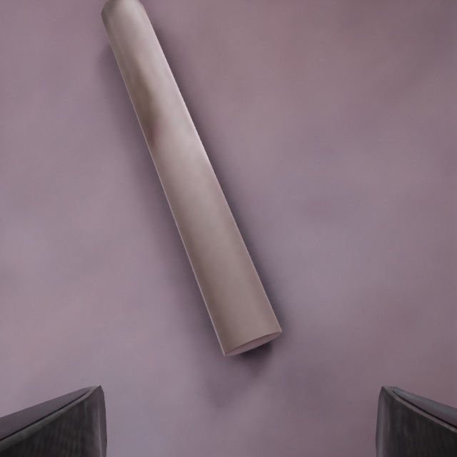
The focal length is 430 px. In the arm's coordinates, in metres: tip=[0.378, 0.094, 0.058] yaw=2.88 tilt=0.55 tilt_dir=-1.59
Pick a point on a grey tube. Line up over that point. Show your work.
Grey tube: pixel (188, 168)
Where the gripper would land: (271, 400)
Gap right in the image ≈ -0.034 m
Gap up in the image ≈ 0.099 m
Image right, in the arm's axes = (cos(yaw), sin(yaw)) = (cos(2.88), sin(2.88)) = (-0.966, 0.259)
Image up, in the arm's axes = (-sin(yaw), cos(yaw)) = (-0.259, -0.966)
Move = gap right × image right + gap up × image up = -0.034 × (-0.966, 0.259) + 0.099 × (-0.259, -0.966) = (0.007, -0.104) m
New position = tip + move = (0.378, 0.094) + (0.007, -0.104) = (0.385, -0.010) m
Distance to move = √(0.007² + (-0.104)²) = 0.104 m
Lined up before the move (within 0.02 m)? 0.104 ≥ 0.02, so no
